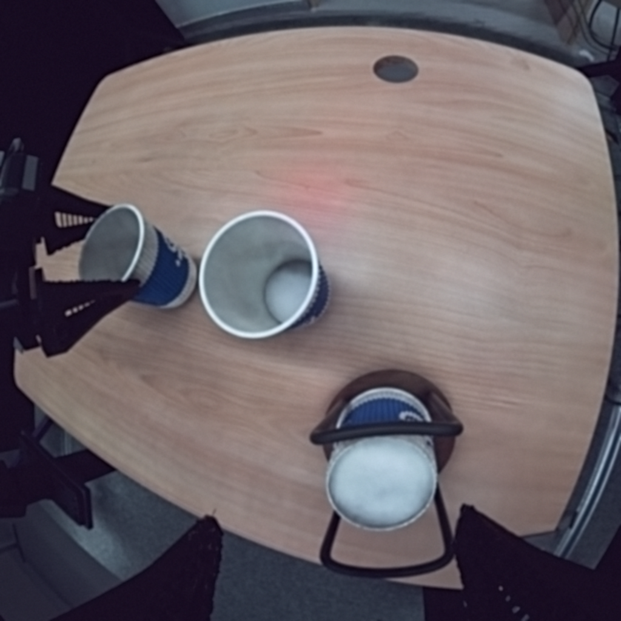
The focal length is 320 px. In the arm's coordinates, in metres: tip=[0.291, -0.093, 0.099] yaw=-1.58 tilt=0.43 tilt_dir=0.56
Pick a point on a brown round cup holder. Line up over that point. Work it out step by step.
Brown round cup holder: at (439, 412)
Where the gripper would land: (359, 463)
Error right in the picture ≈ 0.043 m
Error up in the picture ≈ 0.023 m
Picture right, in the arm's axes = (cos(yaw), sin(yaw)) = (cos(-1.58), sin(-1.58)) = (-0.009, -1.000)
Picture up, in the arm's axes = (-sin(yaw), cos(yaw)) = (1.000, -0.009)
Move = error right * picture right + error up * picture up = 0.043 * (-0.009, -1.000) + 0.023 * (1.000, -0.009) = (0.023, -0.043) m
Goal = tip + move = (0.291, -0.093) + (0.023, -0.043) = (0.314, -0.136) m
Length of the move = sqrt(0.023^2 + (-0.043)^2) = 0.049 m
Lined up to begin with (within 0.02 m)? 0.049 >= 0.02, so no
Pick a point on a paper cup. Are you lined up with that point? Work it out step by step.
Paper cup: at (245, 294)
Where the gripper would land: (359, 463)
Error right in the picture ≈ -0.091 m
Error up in the picture ≈ 0.098 m
Picture right, in the arm's axes = (cos(yaw), sin(yaw)) = (cos(-1.58), sin(-1.58)) = (-0.009, -1.000)
Picture up, in the arm's axes = (-sin(yaw), cos(yaw)) = (1.000, -0.009)
Move = error right * picture right + error up * picture up = -0.091 * (-0.009, -1.000) + 0.098 * (1.000, -0.009) = (0.099, 0.090) m
Goal = tip + move = (0.291, -0.093) + (0.099, 0.090) = (0.390, -0.003) m
Length of the move = sqrt(0.099^2 + 0.090^2) = 0.134 m
Lined up (within 0.02 m)? 0.134 >= 0.02, so no
